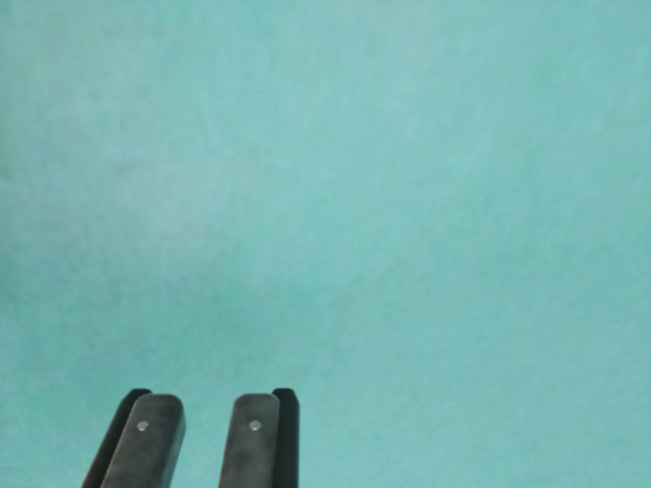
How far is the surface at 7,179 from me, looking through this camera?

18.0 cm.

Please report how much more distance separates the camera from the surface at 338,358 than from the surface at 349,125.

4.2 cm.

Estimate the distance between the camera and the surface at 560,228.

18.9 cm.

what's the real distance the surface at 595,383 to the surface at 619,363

1.2 cm.

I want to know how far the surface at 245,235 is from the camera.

18.9 cm.

